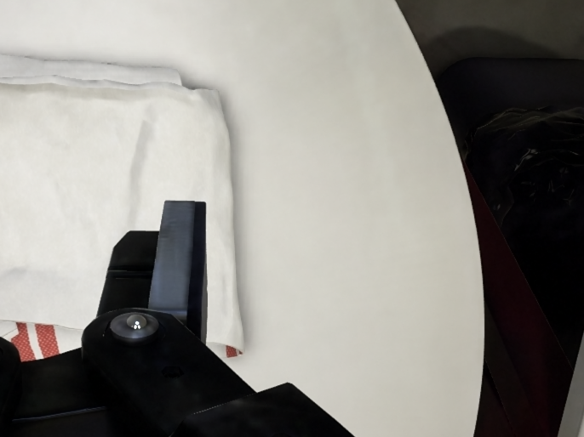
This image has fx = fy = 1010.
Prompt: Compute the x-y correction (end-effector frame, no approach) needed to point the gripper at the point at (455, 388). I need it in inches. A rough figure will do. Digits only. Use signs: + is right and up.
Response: (4, -10)

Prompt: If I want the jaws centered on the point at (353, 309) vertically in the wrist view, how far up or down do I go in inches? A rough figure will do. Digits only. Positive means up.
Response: -8

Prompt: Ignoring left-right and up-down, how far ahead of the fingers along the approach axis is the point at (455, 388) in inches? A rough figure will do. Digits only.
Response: 13

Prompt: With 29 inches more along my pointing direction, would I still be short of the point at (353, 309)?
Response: No

